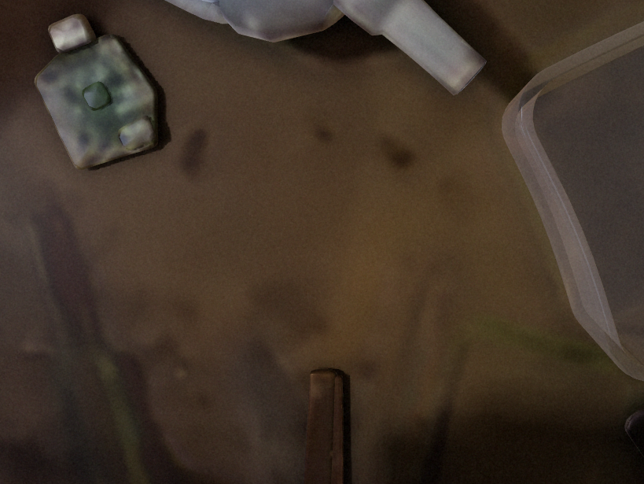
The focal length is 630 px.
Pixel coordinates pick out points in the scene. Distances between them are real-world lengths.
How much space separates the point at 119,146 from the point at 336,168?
0.147ft

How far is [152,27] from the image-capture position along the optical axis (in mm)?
130

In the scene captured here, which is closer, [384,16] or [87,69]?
[384,16]

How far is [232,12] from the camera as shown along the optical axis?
10.7cm

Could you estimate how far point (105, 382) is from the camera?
0.458 feet

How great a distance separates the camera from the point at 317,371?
0.444 ft

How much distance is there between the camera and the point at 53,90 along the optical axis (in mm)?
130

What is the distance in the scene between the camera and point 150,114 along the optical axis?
0.13m

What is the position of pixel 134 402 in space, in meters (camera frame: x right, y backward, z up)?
(-0.041, -0.140, -0.035)

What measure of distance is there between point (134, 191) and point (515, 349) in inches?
3.45

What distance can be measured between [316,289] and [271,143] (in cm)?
3.2

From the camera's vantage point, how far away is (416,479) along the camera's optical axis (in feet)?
0.46

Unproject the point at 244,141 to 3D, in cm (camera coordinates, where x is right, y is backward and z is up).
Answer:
(-1.6, -13.3, 2.1)

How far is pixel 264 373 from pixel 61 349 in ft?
0.14

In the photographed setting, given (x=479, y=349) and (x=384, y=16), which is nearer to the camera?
(x=384, y=16)

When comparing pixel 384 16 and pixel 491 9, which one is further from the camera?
pixel 491 9

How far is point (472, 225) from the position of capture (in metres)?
0.13
